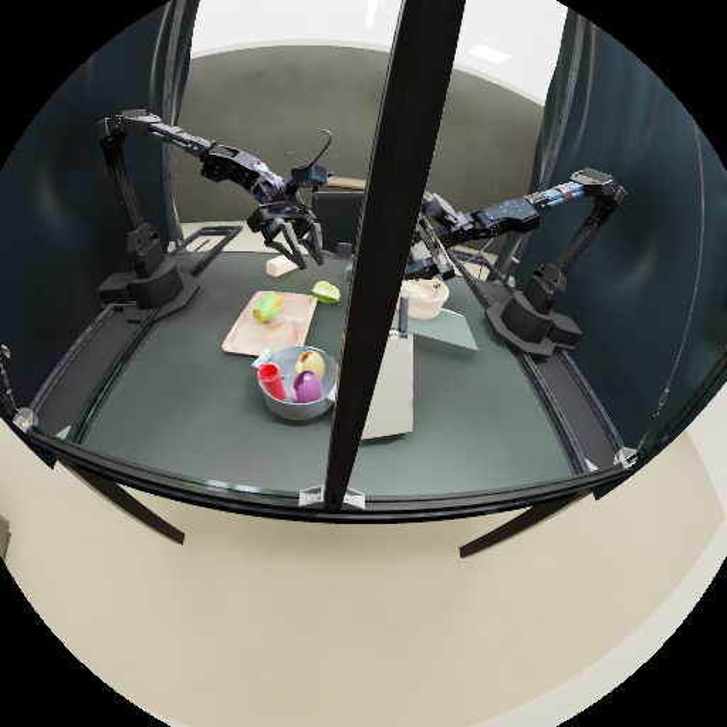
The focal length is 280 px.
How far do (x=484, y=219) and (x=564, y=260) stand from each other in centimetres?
23.5

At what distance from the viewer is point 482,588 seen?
0.791 m

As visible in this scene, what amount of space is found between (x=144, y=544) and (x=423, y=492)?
1.126 metres

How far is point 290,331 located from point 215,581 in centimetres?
92.8

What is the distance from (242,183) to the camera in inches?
16.32

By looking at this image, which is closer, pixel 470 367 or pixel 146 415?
pixel 146 415

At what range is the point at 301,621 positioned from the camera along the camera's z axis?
0.657m

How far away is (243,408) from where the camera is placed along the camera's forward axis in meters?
0.397

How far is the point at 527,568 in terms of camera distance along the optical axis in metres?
0.843

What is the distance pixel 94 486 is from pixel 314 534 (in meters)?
0.766

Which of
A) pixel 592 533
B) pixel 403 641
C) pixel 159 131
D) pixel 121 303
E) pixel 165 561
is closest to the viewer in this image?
pixel 159 131

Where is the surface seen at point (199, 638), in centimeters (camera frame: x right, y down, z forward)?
(-55.6, 93.1, 51.2)

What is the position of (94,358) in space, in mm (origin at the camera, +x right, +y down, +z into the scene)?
(-560, -10, 401)

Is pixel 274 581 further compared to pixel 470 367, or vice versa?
pixel 274 581

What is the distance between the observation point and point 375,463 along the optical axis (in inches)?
14.41

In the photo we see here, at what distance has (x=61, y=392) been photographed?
12.69 inches

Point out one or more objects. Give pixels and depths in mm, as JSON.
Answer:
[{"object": "red cup", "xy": [267, 372], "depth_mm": 369}, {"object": "purple egg-shaped toy", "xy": [313, 389], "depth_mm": 363}]

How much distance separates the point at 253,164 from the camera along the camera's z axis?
1.263 feet
